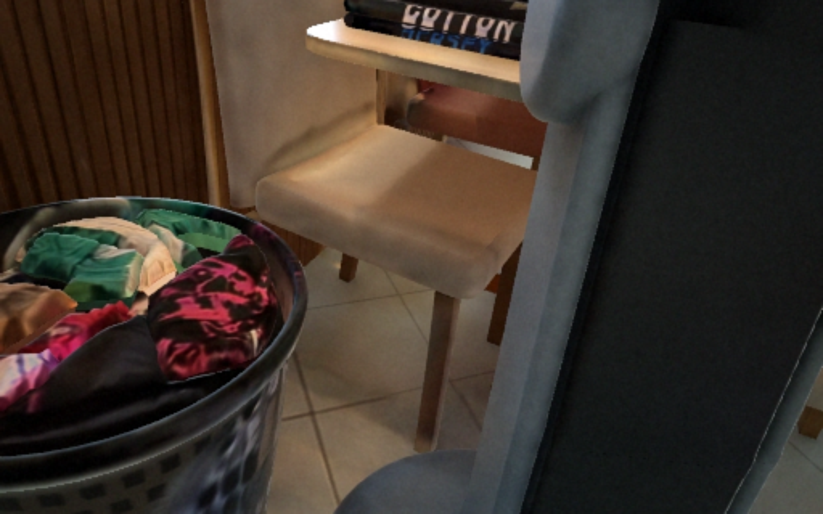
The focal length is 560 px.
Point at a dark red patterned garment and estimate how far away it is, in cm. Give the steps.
Pixel: (216, 305)
Edges: (148, 329), (276, 291)
Span in pixels = sqrt((276 - 148)^2 + (329 - 291)^2) = 134 px
Physical span ≈ 13.4 cm
Depth = focal length * physical span / span in pixels = 560 * 13.4 / 134 = 56.0 cm
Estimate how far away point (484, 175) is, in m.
1.117
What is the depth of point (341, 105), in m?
1.138
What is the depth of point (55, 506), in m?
0.453
